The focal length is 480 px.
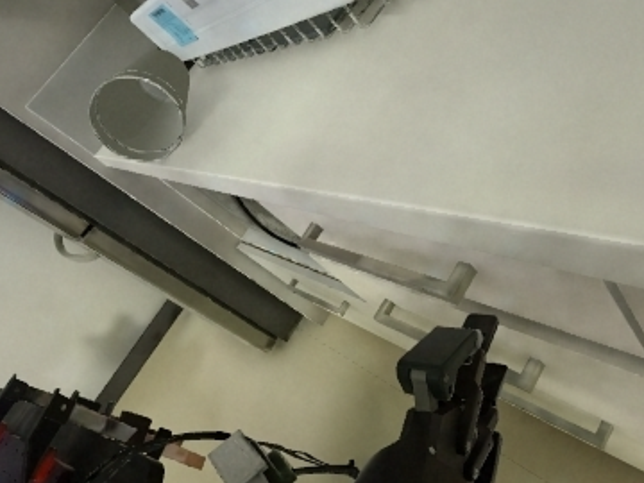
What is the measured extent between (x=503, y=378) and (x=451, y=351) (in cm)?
10.7

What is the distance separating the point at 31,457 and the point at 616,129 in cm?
64.0

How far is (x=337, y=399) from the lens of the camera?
136.7 centimetres

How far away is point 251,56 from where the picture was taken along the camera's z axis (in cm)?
70.4

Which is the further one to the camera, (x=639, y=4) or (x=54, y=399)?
(x=54, y=399)

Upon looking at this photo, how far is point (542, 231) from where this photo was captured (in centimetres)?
20.6

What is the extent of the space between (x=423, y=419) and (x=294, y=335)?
1.435 m

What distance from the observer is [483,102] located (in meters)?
0.284

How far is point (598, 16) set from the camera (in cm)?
25.8

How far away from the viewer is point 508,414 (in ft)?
3.306

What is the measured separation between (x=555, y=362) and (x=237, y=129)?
41.7cm

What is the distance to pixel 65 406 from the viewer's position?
585mm

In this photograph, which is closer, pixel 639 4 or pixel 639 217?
pixel 639 217

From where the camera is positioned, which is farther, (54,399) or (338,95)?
(54,399)

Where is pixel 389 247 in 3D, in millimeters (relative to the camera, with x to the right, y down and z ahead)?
(67, 7, 458)

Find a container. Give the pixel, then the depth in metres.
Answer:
[117,108], 0.755 metres

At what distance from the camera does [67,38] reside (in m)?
1.089

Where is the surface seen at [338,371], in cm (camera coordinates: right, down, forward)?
(5.7, 39.0, 142.6)
